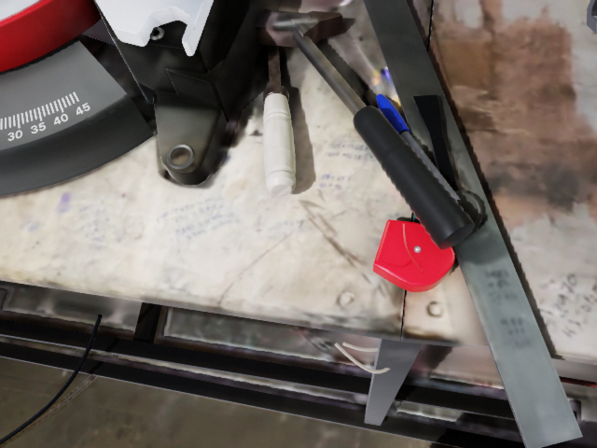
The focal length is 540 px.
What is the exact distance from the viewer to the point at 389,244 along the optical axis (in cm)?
36.6

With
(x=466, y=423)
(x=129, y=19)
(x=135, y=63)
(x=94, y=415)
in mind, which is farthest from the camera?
(x=94, y=415)

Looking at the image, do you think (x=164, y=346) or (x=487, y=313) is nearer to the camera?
(x=487, y=313)

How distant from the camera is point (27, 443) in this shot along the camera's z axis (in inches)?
42.49

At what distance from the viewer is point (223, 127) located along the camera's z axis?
429 mm

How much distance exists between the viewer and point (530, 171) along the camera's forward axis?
1.301 feet

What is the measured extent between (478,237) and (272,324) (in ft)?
2.664

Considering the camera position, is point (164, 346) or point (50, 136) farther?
point (164, 346)

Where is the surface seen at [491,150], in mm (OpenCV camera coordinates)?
(145, -55, 406)

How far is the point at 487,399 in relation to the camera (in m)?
0.982

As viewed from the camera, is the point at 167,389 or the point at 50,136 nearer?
the point at 50,136

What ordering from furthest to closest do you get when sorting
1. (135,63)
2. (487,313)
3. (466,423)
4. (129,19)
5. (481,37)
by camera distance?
(466,423), (481,37), (135,63), (129,19), (487,313)

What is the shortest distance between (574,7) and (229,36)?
0.959ft

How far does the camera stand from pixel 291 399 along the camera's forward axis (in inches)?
40.74

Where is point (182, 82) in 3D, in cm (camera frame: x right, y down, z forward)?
(-8.7, -10.6, 40.8)

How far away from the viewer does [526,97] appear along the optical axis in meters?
0.423

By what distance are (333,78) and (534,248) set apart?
19.0cm

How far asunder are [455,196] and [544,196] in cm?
7.7

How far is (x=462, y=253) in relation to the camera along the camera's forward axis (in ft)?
1.185

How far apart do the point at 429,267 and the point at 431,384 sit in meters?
0.772

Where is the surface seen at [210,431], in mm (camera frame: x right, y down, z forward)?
(-171, 402, 1056)

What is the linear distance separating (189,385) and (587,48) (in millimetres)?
895

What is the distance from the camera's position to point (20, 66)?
424 mm
